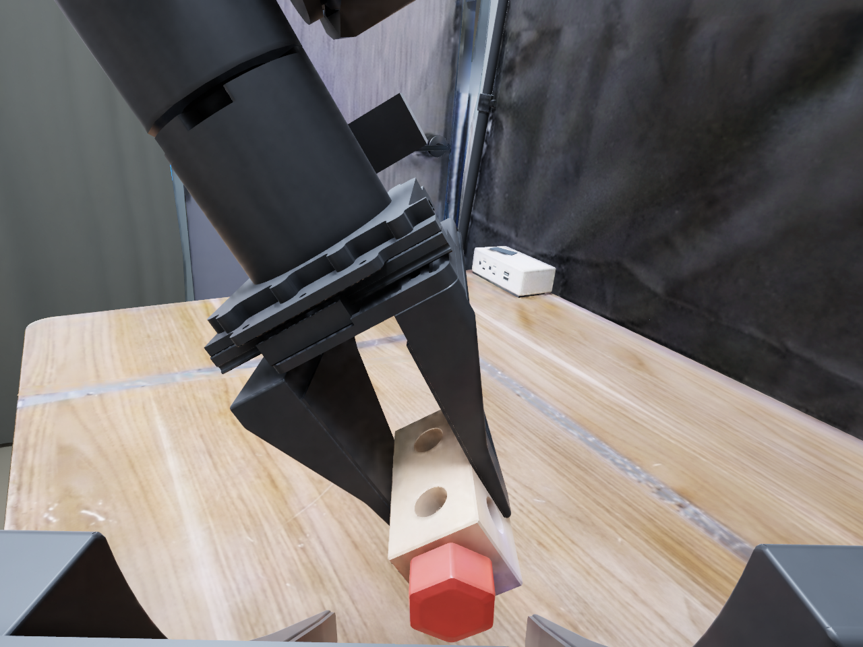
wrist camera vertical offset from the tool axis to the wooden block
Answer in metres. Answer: Up: 0.015 m.
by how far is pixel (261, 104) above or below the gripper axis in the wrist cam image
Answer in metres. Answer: Up: 0.128 m.
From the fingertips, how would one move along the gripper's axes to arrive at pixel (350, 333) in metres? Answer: Left: 0.023 m, up: 0.068 m and forward: 0.038 m.
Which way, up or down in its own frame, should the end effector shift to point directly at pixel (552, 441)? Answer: Down.
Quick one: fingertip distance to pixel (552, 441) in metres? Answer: 0.411 m.
